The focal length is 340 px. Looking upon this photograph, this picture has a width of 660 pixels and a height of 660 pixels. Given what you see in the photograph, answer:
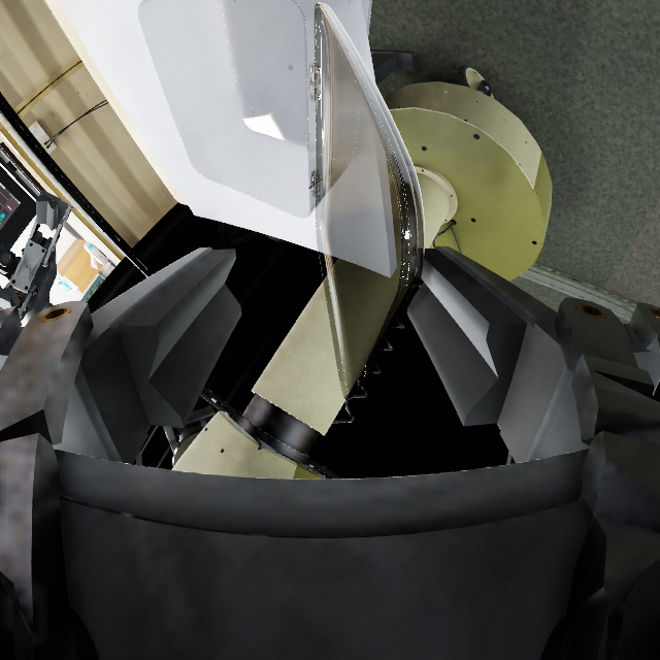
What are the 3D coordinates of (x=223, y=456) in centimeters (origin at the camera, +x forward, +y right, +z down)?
(47.6, -16.2, 19.1)

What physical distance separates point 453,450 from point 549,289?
77.1 cm

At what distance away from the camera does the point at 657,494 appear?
0.013 metres

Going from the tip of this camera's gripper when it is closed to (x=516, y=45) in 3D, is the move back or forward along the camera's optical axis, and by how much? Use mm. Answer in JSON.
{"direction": "forward", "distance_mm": 438}

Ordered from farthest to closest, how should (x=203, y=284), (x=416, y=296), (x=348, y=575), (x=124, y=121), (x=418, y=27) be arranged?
(x=418, y=27) → (x=124, y=121) → (x=416, y=296) → (x=203, y=284) → (x=348, y=575)

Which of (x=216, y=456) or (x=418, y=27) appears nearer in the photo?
(x=216, y=456)

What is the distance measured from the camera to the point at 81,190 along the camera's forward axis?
1.252 metres

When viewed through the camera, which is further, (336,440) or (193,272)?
(336,440)

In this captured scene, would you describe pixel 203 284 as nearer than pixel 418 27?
Yes

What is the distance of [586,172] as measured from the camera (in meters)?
0.720

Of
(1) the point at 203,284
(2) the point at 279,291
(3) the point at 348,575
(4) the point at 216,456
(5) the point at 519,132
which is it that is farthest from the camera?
(2) the point at 279,291

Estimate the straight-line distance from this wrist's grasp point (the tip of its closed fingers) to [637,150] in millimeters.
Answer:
1035

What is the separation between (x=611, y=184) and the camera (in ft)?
2.257

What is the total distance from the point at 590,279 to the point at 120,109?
1.532 metres

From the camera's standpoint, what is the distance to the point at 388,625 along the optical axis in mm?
13

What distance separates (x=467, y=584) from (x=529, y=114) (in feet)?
3.469

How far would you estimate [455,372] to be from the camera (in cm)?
6.8

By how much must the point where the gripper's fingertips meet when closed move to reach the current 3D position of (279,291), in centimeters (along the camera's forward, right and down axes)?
(179.3, -28.0, -20.1)

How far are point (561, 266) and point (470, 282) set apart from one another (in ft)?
4.373

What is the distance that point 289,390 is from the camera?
0.543 m

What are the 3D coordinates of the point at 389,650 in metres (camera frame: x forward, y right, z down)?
(0.012, 0.003, 0.017)

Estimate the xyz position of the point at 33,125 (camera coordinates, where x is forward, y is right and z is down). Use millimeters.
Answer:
(874, -1269, -876)

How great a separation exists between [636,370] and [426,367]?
1502 millimetres

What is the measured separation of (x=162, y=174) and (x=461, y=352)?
829 mm

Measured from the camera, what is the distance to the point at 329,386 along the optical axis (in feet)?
1.839

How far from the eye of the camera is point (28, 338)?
3.3 cm

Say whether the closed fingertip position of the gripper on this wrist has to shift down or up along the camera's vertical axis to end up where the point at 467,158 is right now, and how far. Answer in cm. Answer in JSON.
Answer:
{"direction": "up", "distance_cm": 34.4}
